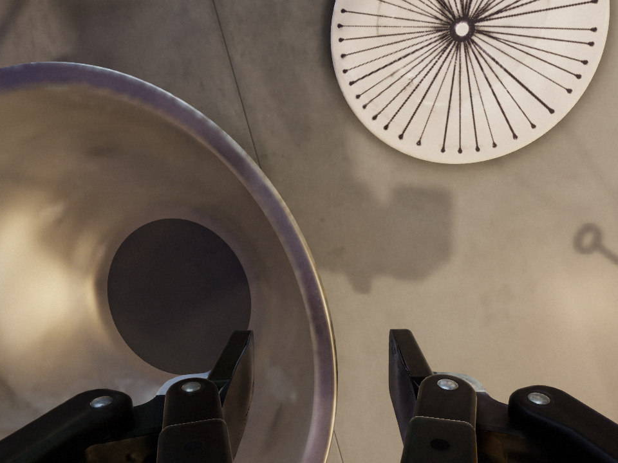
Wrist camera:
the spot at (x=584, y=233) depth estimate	18.5 centimeters
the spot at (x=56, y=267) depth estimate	23.8 centimeters
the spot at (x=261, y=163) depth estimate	21.7 centimeters
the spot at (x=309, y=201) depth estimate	21.4 centimeters
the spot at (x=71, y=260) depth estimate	23.9 centimeters
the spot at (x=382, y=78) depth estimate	19.0 centimeters
